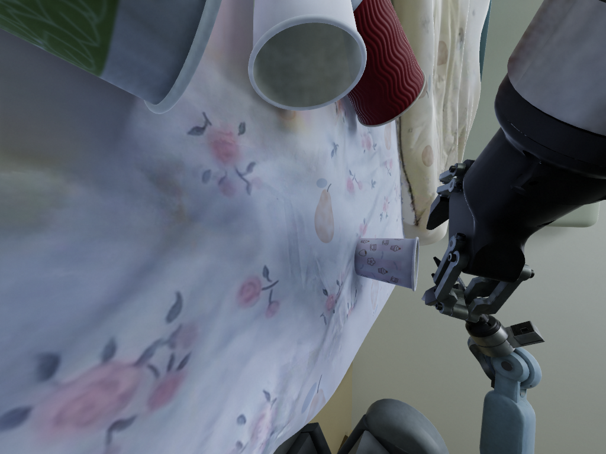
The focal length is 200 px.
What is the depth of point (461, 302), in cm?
15.1
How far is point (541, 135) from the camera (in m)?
0.07
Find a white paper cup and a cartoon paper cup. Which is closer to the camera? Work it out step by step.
White paper cup: at (324, 43), depth ≈ 15.1 cm
Cartoon paper cup: at (403, 260), depth ≈ 23.6 cm
Depths: 15.1 < 23.6
Answer: white paper cup
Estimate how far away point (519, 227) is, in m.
0.11
